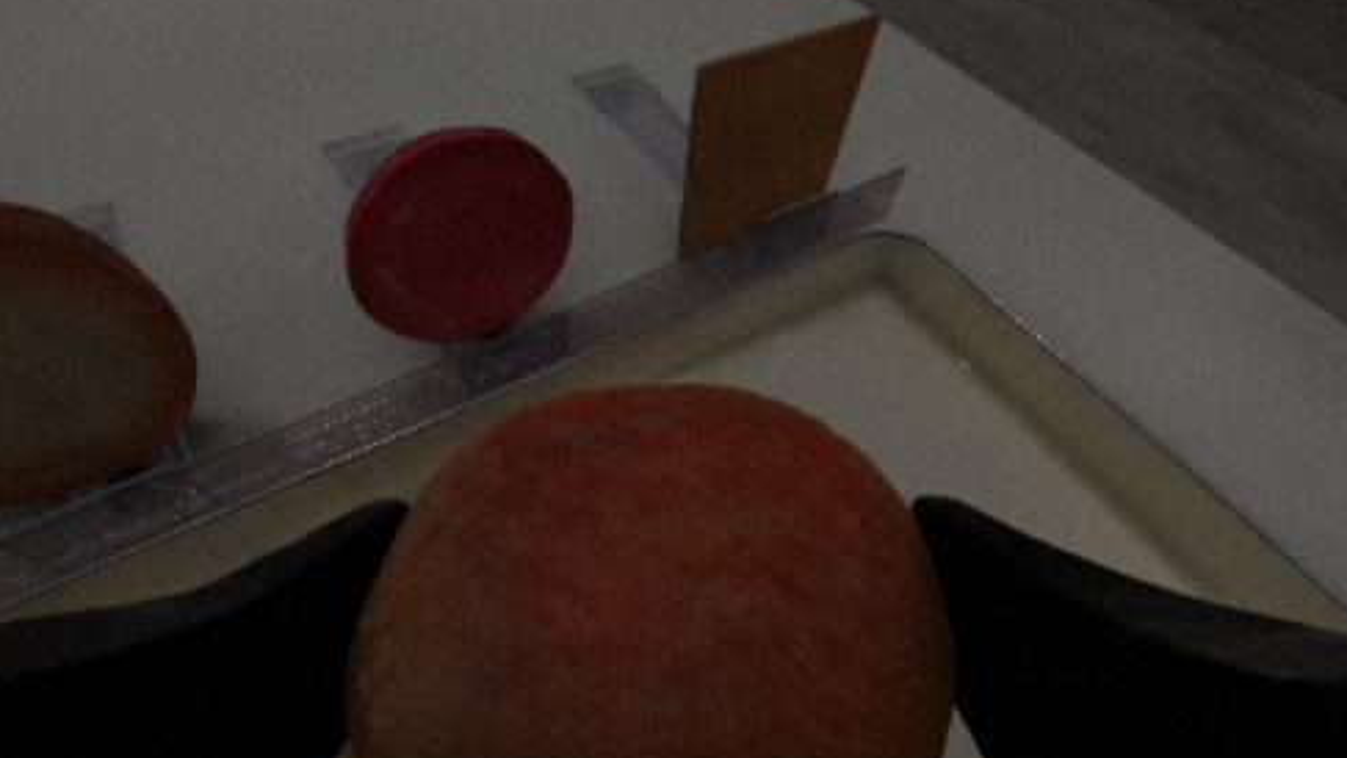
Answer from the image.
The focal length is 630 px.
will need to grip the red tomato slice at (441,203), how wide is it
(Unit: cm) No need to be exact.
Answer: 8
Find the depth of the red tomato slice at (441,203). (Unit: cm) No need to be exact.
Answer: 19
